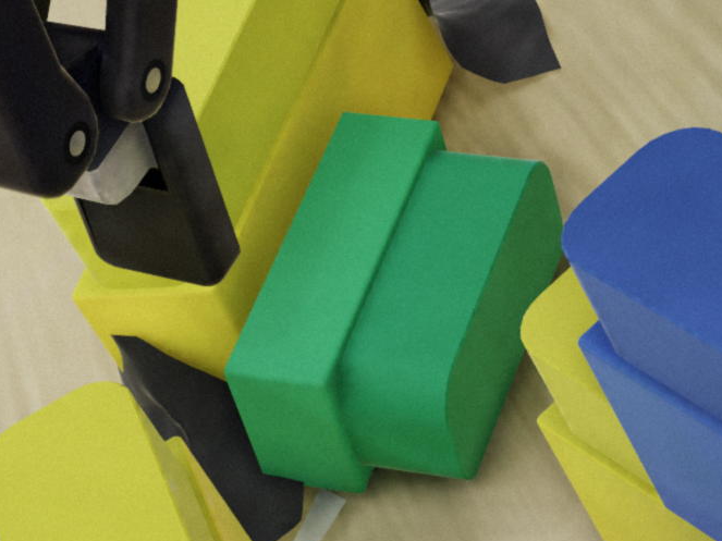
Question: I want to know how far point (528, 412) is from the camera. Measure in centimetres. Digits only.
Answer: 53.2

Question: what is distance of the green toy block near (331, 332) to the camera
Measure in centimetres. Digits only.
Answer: 51.8

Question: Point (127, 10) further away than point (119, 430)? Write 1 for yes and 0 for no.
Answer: 0

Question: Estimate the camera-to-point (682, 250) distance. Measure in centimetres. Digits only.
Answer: 40.1

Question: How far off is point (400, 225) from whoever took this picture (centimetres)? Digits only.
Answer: 53.4

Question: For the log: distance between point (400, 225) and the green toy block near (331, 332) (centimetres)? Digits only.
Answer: 2.7

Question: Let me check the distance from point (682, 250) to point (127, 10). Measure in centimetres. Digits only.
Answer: 8.0

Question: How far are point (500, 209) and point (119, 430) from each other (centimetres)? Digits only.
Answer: 8.8

